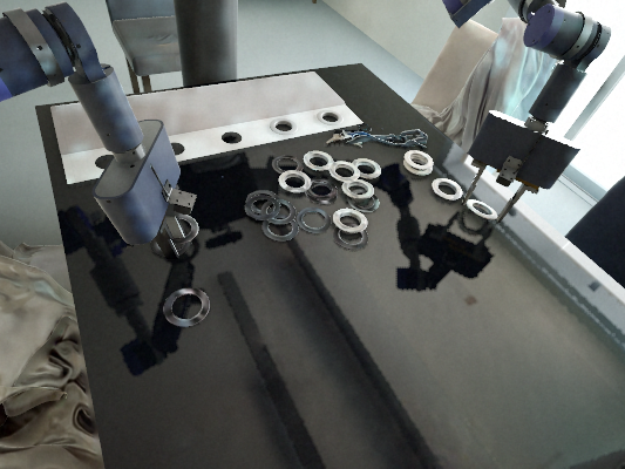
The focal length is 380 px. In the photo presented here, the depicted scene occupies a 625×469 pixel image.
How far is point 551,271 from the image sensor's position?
28.63 inches

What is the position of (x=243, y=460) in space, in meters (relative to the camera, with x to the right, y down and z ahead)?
(-0.082, 0.267, 0.454)

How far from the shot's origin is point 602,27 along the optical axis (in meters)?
0.58

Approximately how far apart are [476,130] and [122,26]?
1.65 meters

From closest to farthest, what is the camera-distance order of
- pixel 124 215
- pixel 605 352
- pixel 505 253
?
pixel 124 215, pixel 605 352, pixel 505 253

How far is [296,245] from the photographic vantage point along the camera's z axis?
26.74 inches

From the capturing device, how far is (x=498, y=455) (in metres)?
0.50

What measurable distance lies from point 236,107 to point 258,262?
0.45m

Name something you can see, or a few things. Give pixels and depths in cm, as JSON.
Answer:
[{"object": "white sheet", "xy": [311, 97], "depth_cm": 99.6}, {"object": "keys", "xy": [364, 136], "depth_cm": 92.8}]

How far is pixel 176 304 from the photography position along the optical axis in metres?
0.57

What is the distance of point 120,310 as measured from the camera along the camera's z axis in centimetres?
55.3

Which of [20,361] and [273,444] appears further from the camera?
[20,361]

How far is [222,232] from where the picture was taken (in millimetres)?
674

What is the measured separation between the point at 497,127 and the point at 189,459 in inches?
27.37

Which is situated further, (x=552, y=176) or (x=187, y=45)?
(x=187, y=45)

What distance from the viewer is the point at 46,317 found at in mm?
716

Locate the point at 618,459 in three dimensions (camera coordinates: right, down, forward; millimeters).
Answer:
(406, 298, 520)

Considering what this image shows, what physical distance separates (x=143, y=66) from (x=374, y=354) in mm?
1629
